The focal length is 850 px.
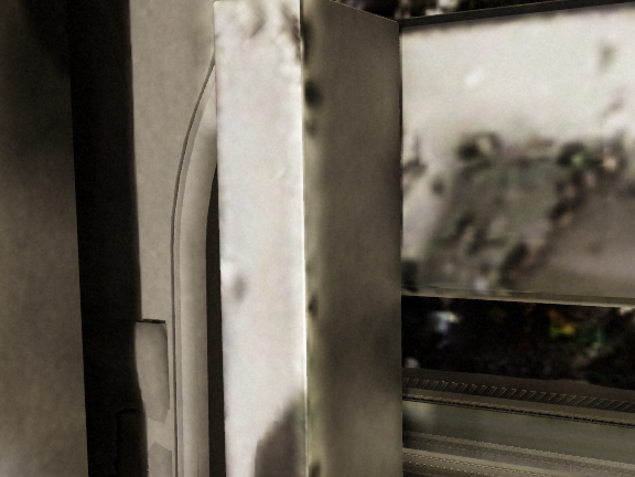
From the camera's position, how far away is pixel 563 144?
0.416ft

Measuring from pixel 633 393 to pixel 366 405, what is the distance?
0.044 metres

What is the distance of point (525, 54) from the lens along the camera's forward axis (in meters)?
0.129

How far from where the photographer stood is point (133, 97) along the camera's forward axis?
150 millimetres

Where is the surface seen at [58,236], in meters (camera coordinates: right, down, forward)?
(-0.041, 0.000, 0.136)

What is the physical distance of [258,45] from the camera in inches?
4.58

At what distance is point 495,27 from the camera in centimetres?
13.1

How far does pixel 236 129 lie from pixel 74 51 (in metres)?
0.053

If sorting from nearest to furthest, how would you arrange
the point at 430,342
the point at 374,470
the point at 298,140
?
the point at 298,140
the point at 374,470
the point at 430,342

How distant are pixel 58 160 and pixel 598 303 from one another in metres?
0.086

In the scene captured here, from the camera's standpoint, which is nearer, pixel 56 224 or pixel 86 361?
pixel 56 224

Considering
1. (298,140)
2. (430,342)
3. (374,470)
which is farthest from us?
(430,342)

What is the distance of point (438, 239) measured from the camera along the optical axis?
13.9cm

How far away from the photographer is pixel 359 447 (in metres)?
0.131

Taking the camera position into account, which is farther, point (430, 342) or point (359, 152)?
point (430, 342)

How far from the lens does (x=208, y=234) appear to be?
0.486 feet

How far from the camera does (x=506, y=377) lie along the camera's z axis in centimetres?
15.1

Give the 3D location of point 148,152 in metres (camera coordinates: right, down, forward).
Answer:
(-0.030, -0.015, 0.149)

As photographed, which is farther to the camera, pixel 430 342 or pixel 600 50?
pixel 430 342

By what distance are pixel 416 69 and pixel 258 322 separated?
0.164ft

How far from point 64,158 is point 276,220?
0.041 m

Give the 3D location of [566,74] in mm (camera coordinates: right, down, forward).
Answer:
(37, -24, 126)

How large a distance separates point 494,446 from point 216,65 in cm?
7.4
